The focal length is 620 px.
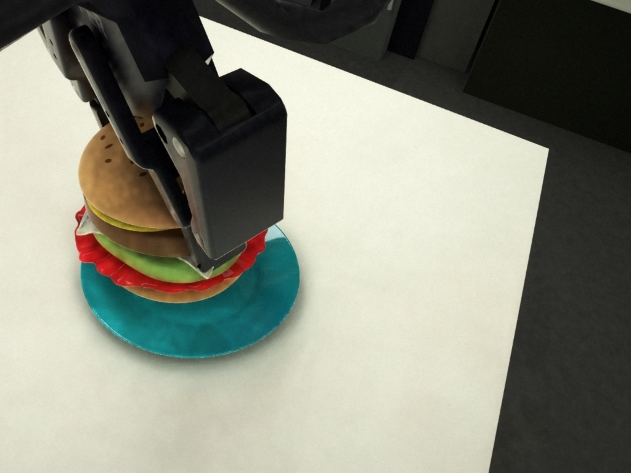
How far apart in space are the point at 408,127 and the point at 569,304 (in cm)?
116.3

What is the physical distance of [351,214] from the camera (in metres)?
0.344

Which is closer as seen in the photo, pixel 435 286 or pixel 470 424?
pixel 470 424

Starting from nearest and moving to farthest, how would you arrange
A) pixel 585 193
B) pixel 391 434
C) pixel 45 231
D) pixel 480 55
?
1. pixel 391 434
2. pixel 45 231
3. pixel 585 193
4. pixel 480 55

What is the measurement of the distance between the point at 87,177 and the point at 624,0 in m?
1.863

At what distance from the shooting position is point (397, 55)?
2073 mm

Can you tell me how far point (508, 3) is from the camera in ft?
5.775

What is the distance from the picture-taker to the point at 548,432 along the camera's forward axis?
3.875 ft

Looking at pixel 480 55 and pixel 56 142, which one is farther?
pixel 480 55

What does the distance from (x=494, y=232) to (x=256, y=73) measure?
0.633 feet

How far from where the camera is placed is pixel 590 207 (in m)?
1.692

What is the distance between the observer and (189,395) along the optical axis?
0.252m

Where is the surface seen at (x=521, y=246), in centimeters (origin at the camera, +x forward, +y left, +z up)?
(35.3, -11.8, -0.5)

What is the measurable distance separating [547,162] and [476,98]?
1.066 feet

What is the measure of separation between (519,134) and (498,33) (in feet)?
1.003

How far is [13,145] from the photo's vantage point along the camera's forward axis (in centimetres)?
33.2

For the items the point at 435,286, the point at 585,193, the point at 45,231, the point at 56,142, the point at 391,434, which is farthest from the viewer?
the point at 585,193

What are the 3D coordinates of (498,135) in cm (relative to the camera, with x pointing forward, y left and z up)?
(42.6, -12.6, 7.0)

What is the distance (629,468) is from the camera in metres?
1.161

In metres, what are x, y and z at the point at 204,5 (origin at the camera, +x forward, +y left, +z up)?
(2.057, 0.371, 0.770)

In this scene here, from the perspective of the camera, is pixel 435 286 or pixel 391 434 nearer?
pixel 391 434

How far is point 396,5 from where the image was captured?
1881 millimetres

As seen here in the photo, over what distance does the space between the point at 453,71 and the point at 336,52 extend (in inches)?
15.80
